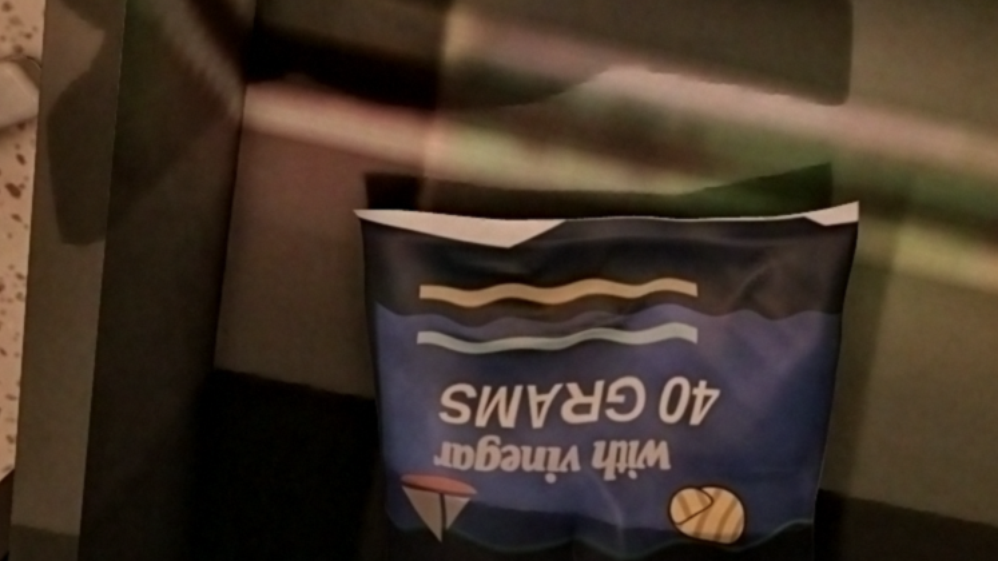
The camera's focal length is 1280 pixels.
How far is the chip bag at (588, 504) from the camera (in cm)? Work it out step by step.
True size ≈ 12.6 cm
Opposite edges: (384, 508), (816, 500)
Apparent size = √((816 − 384)² + (508 − 500)²) = 432 px
Depth = focal length × true size ÷ apparent size = 1280 × 12.6 ÷ 432 = 37.3 cm
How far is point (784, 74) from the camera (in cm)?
36.6
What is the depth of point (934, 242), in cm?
38.4
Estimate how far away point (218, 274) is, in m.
0.379
